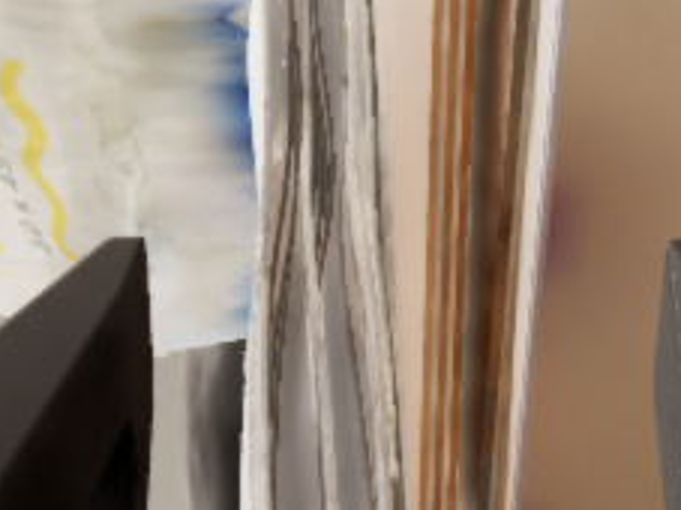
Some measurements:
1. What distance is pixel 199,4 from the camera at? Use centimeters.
about 96.8 cm
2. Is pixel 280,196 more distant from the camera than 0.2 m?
yes
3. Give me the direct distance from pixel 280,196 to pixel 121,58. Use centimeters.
about 53.2 cm
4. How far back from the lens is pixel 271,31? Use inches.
about 19.9 in
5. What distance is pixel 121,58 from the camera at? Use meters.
about 0.962 m
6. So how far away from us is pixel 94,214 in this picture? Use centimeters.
about 98.6 cm
